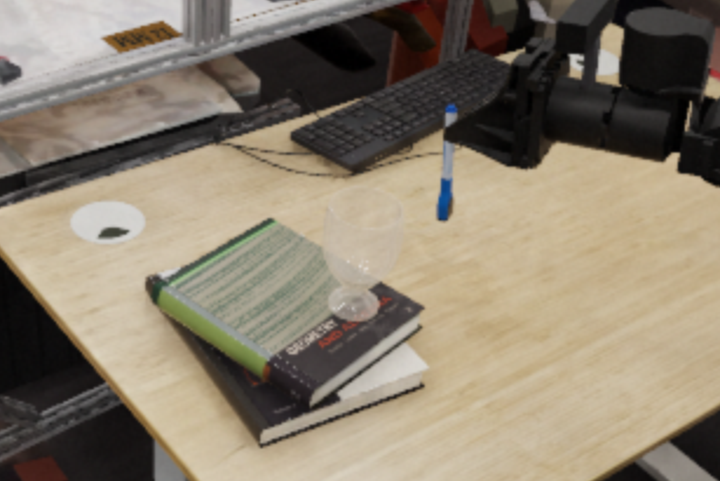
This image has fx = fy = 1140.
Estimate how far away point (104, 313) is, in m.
1.334
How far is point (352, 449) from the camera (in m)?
1.209
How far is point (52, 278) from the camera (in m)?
1.373
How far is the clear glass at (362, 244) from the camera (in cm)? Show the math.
True size ≈ 14.9 cm
Edge pixels: (362, 185), (362, 320)
Size in pixels = 320 - 185 = 135 px
Depth = focal length × true size / size in pixels = 1140 × 14.9 / 135 = 125.8 cm
